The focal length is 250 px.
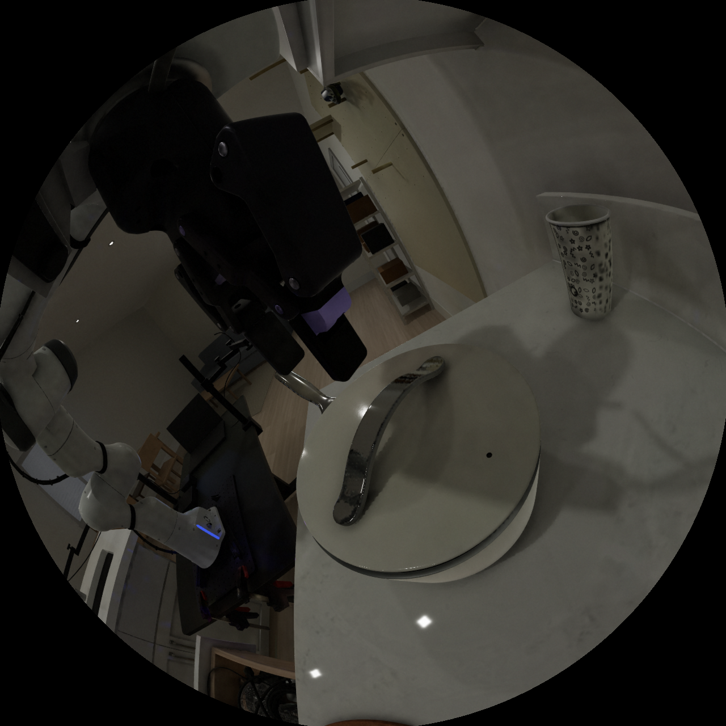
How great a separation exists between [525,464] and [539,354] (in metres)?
0.24

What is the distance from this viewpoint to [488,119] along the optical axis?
32.0 cm

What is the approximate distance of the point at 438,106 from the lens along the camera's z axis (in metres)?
0.41

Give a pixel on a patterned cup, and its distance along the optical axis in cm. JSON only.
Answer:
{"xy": [579, 239], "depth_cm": 20.2}

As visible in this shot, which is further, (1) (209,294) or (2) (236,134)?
(1) (209,294)

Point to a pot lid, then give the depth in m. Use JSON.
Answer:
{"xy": [386, 467], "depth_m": 0.171}

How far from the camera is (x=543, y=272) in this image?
0.41 m

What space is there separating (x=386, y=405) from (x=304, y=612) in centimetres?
26.6

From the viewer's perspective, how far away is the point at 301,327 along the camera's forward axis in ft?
0.31

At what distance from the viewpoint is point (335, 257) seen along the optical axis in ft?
0.23

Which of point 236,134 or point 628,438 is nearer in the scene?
point 236,134

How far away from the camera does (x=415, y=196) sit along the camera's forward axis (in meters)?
1.05

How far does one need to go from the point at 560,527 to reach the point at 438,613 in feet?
0.43

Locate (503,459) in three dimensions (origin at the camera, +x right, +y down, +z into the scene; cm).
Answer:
(8.4, 5.8, 12.7)

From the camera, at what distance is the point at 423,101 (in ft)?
1.43

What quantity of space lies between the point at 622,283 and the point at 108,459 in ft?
3.54

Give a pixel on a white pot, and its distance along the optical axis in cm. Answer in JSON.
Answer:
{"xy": [439, 572], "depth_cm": 10.0}

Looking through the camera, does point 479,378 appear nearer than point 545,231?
Yes

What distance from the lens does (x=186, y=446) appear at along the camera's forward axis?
117.6 cm

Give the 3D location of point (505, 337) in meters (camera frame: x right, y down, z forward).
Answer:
(0.223, -0.040, 0.354)
